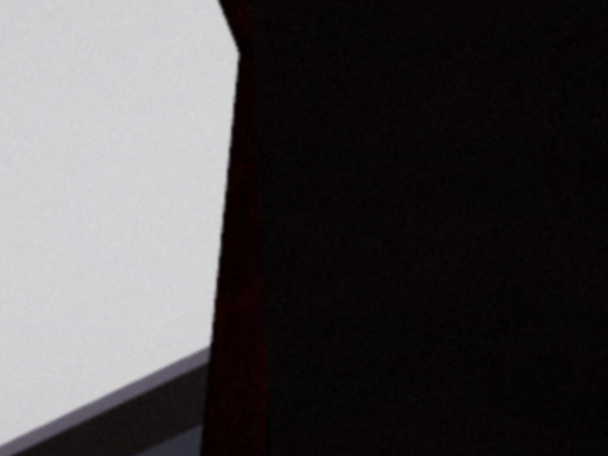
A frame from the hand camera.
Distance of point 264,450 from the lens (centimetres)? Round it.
Maybe 26 cm.
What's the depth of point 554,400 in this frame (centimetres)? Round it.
Its depth is about 3 cm.
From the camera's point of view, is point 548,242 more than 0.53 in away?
Yes.
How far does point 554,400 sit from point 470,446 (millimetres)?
Roughly 2 mm.
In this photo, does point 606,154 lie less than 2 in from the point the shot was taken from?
Yes.
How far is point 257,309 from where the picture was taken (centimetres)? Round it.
That's 29 cm.
